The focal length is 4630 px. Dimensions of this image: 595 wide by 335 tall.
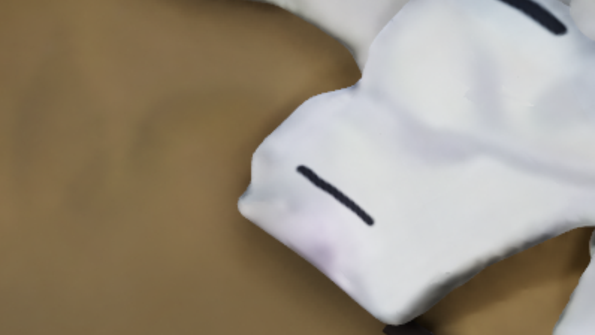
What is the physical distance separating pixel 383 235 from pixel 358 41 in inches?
3.11

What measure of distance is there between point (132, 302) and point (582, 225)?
15.2 centimetres

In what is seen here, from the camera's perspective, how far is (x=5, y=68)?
1591mm

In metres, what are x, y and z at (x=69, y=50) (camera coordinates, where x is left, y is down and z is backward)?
(0.079, -0.040, -1.596)

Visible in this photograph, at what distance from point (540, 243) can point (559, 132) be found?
42 millimetres

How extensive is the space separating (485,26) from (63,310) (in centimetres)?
16.9

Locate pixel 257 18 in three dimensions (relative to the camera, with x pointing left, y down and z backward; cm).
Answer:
(1.4, -5.2, -160.5)

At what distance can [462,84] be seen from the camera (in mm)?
1531

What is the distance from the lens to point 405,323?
1.548m

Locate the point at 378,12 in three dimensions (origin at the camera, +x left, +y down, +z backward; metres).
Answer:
(-0.028, -0.053, -1.574)

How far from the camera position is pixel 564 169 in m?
1.527

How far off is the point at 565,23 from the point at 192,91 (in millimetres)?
137

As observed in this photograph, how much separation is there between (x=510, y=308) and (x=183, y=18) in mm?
154

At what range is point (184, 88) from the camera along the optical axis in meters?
1.586

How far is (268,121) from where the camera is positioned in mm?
1581

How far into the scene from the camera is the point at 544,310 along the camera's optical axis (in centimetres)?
156.9

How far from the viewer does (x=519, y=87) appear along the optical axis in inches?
59.99

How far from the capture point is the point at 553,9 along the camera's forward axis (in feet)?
5.039
